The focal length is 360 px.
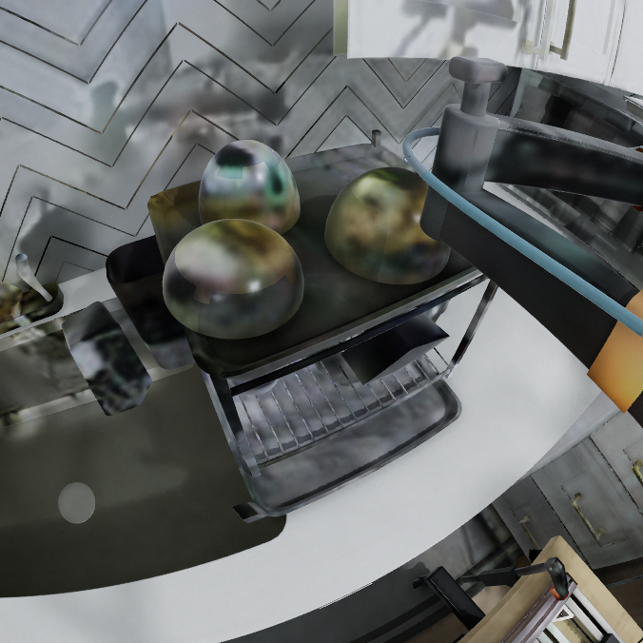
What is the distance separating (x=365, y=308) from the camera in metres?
0.26

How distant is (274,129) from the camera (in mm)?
579

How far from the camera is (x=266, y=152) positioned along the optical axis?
10.73 inches

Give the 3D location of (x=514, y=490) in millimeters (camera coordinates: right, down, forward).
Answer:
(612, 535, 953)

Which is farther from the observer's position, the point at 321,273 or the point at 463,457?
the point at 463,457

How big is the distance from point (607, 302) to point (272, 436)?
0.39m

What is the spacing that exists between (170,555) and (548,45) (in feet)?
3.04

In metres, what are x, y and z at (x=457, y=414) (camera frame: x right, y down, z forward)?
(0.172, 0.118, 0.428)

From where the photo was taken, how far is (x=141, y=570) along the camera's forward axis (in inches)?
19.08

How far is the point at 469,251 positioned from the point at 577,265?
1.87 inches

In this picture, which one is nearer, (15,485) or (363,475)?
(363,475)

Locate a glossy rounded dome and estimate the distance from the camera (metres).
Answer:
(239,263), 0.214 metres

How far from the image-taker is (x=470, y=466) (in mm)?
410

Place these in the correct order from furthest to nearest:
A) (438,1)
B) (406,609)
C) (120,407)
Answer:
(406,609) → (120,407) → (438,1)

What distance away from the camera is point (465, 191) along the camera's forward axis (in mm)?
128

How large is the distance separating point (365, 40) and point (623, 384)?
0.29m

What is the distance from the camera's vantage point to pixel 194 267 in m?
0.21

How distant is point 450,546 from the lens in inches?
42.84

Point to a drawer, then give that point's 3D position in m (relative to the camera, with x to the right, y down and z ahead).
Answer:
[582,513], at (0.673, 0.498, 0.674)
